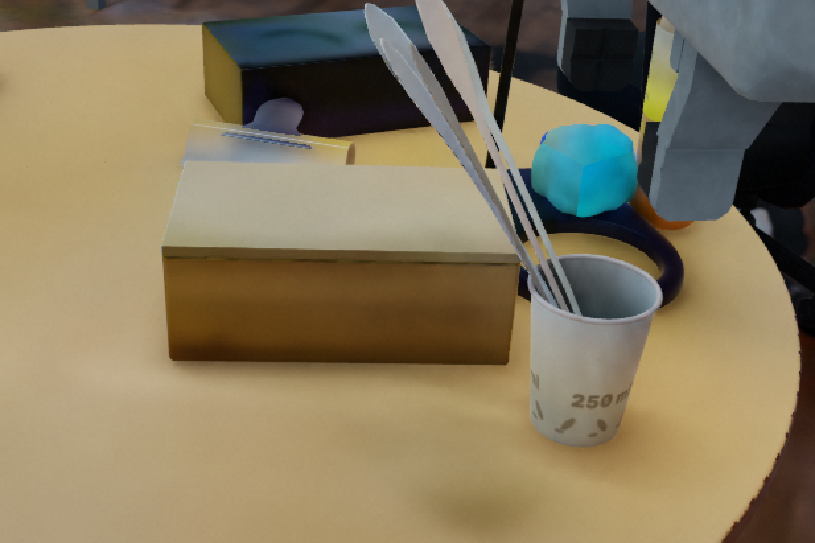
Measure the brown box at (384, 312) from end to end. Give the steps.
True size ≈ 22.6 cm
Edge pixels: (165, 308), (515, 315)
Size in the image = √((515 - 165)² + (315 - 308)²) = 350 px
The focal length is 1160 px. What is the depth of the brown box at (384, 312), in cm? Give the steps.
Depth = focal length × true size / size in the image = 1160 × 22.6 / 350 = 74.9 cm
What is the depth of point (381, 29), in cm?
64.6
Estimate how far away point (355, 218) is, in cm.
76.6
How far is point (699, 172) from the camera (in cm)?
25.0
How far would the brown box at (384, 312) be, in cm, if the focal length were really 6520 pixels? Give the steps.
Depth = focal length × true size / size in the image = 6520 × 22.6 / 350 = 421.0 cm
